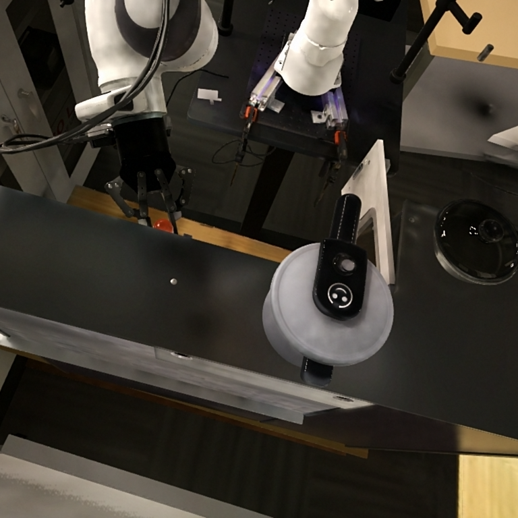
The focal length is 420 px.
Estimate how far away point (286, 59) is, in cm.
109.8
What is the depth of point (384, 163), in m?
0.644
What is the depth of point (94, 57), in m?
0.579
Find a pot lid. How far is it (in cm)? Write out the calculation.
Position in the image: (456, 227)
Opposite edges: (443, 206), (512, 275)
Apparent span = sqrt((512 - 443)^2 + (275 - 206)^2) = 98 px
Real span: about 12.1 cm
Depth = focal length * real span / apparent span = 420 * 12.1 / 98 = 51.9 cm
